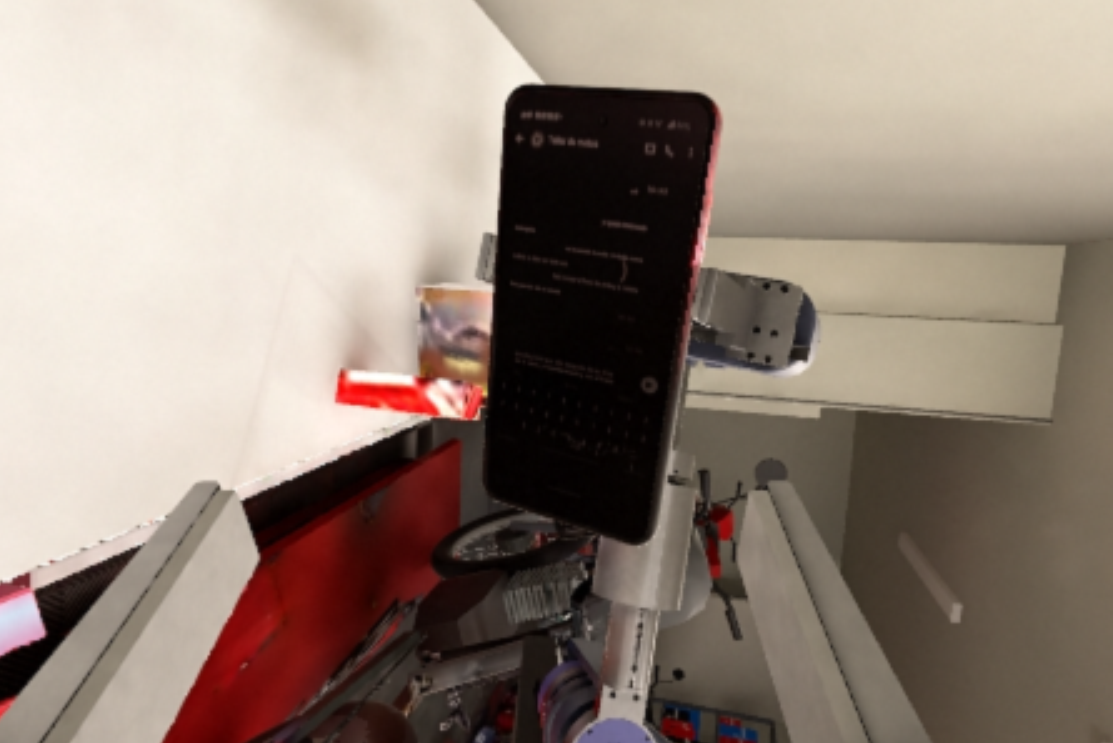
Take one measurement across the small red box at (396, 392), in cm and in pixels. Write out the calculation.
Real size ≈ 9.9 cm
Opposite edges: (337, 387), (480, 401)
Apparent size = √((480 − 337)² + (401 − 387)²) = 144 px
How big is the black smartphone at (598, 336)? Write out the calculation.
Real size ≈ 16.8 cm
Opposite edges: (587, 532), (614, 87)
Apparent size = √((614 − 587)² + (532 − 87)²) = 446 px
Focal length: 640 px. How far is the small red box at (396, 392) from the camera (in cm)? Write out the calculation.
Distance from the camera = focal length × real size ÷ apparent size = 640 × 9.9 ÷ 144 = 44.0 cm
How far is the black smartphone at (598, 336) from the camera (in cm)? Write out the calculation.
Distance from the camera = focal length × real size ÷ apparent size = 640 × 16.8 ÷ 446 = 24.1 cm
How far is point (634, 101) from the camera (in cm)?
21.2
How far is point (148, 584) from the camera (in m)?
0.093
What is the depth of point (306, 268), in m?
0.402
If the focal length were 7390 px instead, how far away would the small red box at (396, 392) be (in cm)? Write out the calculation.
Distance from the camera = focal length × real size ÷ apparent size = 7390 × 9.9 ÷ 144 = 508.1 cm
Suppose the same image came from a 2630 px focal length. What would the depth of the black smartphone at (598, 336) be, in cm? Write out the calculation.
Distance from the camera = focal length × real size ÷ apparent size = 2630 × 16.8 ÷ 446 = 99.1 cm
